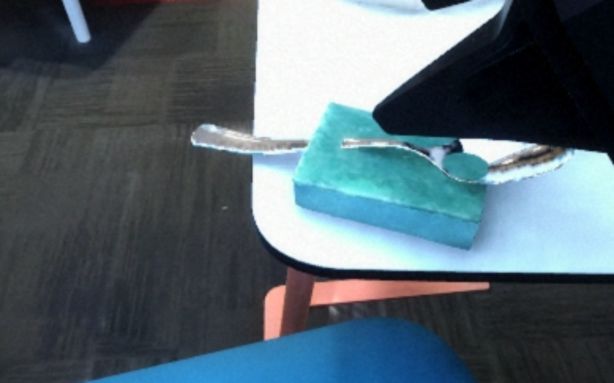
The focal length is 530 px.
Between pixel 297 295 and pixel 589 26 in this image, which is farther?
pixel 297 295

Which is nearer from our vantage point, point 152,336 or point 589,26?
point 589,26

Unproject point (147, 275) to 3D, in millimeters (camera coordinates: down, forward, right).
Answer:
(157, 957, -299)

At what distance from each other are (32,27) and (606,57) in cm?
176.6

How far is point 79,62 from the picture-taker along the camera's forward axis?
1439 millimetres

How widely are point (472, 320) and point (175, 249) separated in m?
0.55

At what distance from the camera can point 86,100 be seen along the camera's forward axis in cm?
132.3

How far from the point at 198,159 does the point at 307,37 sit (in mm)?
860

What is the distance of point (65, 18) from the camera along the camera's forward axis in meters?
1.60

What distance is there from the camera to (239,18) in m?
1.59

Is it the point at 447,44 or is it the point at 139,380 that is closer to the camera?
the point at 447,44

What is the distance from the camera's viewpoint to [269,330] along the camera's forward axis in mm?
876

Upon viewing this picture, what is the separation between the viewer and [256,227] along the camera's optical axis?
0.786 feet

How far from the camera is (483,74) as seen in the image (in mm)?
157

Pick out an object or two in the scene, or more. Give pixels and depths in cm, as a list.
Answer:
- silver spoon (540, 159): 23.0 cm

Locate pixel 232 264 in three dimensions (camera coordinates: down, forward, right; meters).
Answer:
(0.138, 0.979, -0.141)

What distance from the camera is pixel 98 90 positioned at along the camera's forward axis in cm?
135.0

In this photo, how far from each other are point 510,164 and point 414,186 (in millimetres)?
42
